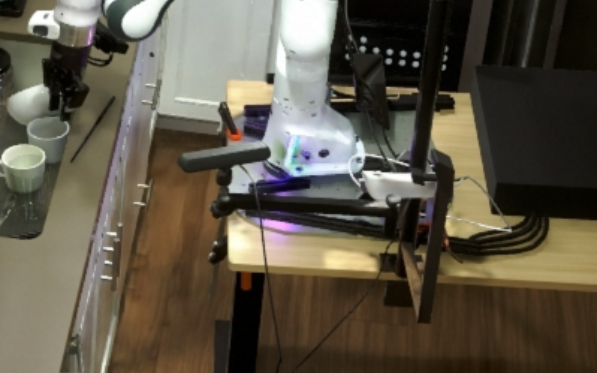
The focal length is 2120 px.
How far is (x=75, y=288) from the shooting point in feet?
12.64

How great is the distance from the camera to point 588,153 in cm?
454.5

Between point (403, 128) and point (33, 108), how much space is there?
0.83 metres

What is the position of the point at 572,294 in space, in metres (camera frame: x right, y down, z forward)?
(0.709, 0.279, 5.509)

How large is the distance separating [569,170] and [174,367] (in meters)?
1.17

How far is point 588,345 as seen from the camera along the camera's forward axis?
5.34 meters

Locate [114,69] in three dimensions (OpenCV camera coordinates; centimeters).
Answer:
(-38.9, -24.7, 446.5)

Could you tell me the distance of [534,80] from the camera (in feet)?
15.64

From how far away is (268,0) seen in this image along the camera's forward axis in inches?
219.22

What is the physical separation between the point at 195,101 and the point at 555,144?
147.4cm

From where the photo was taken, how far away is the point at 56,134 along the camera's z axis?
14.811 ft

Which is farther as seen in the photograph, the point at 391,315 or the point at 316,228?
the point at 391,315

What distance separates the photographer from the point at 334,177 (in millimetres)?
4496

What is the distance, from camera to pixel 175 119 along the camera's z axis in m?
5.80

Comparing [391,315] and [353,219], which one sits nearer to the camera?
[353,219]

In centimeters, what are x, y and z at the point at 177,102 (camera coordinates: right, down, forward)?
(-33.1, -22.9, 576.7)

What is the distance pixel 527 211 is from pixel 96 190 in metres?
0.95

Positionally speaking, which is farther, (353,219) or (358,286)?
(358,286)

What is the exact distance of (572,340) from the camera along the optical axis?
5.35 metres

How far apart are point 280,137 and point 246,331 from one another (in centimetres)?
58.7

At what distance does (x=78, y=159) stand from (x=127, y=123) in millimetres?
488
